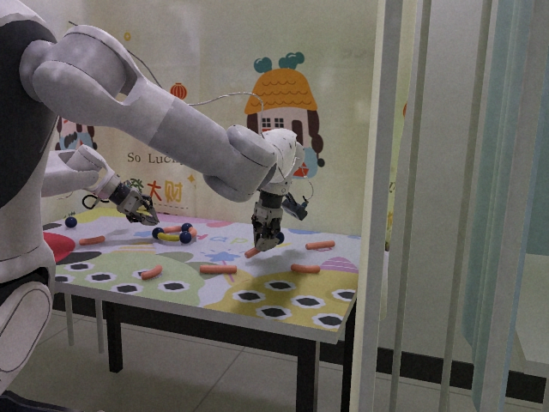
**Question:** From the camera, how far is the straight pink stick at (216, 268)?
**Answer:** Close to 1.15 m.

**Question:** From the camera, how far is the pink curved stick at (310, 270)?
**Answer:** Close to 1.16 m.

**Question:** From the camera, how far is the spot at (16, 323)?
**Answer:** Close to 0.91 m.

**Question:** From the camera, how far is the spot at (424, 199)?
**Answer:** Close to 1.71 m.

